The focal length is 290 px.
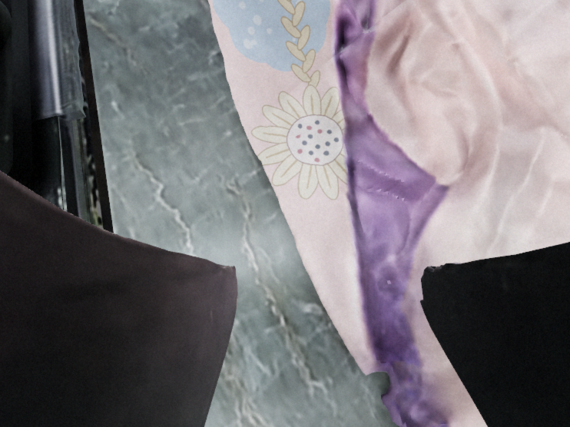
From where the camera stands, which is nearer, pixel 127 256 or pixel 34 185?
pixel 127 256

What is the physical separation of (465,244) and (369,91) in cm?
9.6

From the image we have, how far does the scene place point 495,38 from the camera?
16.9 centimetres

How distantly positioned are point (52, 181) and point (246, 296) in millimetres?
120

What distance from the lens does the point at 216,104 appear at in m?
0.175

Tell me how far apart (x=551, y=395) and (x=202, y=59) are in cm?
21.2

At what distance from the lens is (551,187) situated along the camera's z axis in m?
0.144

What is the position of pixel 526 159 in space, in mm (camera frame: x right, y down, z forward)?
(130, -29, 150)

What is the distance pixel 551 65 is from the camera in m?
0.162

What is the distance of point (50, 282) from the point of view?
0.083ft

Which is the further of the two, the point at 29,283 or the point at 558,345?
the point at 558,345

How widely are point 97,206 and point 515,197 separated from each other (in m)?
0.235

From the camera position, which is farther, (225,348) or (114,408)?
(225,348)

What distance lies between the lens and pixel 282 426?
0.405ft

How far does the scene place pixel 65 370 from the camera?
0.027 meters

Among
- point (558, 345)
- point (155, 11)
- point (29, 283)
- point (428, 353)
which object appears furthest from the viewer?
point (155, 11)

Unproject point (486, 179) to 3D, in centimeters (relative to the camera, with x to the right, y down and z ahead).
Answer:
(10.5, -1.8, 14.7)

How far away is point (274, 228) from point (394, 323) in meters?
0.073

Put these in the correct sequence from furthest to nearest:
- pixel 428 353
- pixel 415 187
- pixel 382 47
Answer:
pixel 382 47 → pixel 415 187 → pixel 428 353

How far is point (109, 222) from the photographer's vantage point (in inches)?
9.33

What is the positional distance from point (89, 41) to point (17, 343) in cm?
23.5

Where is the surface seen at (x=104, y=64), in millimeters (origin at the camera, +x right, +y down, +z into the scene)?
(-112, -94, 188)

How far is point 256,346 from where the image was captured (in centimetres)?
13.4
